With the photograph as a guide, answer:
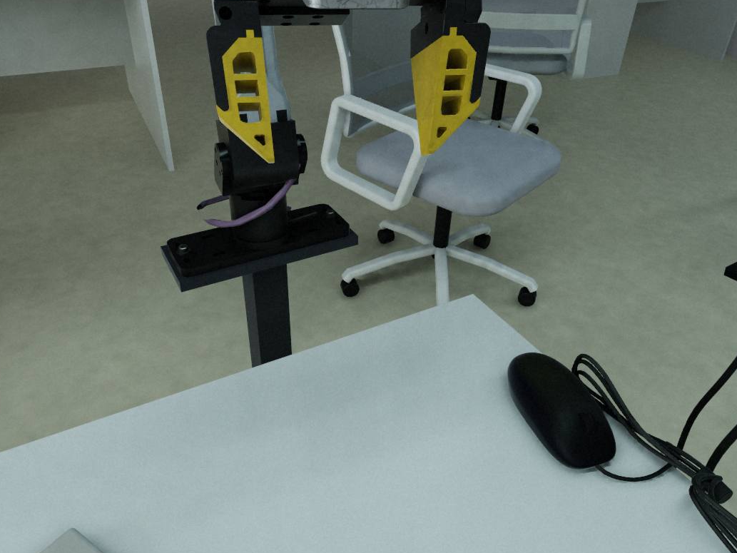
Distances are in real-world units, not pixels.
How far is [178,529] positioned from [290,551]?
8.1cm

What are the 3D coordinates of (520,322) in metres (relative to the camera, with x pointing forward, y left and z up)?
(1.828, -0.456, -0.137)

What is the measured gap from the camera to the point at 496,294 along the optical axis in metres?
1.942

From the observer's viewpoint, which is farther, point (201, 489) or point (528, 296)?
point (528, 296)

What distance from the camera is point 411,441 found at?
49.0 centimetres

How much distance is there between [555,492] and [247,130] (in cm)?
34.2

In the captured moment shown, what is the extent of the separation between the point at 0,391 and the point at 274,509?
1.400 metres

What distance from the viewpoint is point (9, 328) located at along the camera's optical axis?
1.731 meters

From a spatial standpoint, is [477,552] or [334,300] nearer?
[477,552]

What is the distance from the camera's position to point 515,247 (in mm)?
2182

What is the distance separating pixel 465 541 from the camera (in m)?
0.419

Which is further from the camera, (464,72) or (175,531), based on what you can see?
(175,531)

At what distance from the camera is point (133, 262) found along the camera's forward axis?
6.655 ft

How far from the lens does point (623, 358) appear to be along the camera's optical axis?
170.7cm

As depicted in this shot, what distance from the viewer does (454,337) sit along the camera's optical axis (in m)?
0.599

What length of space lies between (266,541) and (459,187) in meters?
1.192

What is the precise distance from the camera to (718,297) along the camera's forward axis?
1.966 metres

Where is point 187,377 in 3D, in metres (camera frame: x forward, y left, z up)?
(1.592, 0.472, -0.265)

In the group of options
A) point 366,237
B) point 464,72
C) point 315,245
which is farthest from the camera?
point 366,237

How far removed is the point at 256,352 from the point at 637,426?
461 mm

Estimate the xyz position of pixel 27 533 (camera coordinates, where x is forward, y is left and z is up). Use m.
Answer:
(0.414, 0.232, -0.175)

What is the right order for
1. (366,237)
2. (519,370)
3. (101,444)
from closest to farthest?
(101,444) < (519,370) < (366,237)

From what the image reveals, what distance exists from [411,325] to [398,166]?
1.040 meters
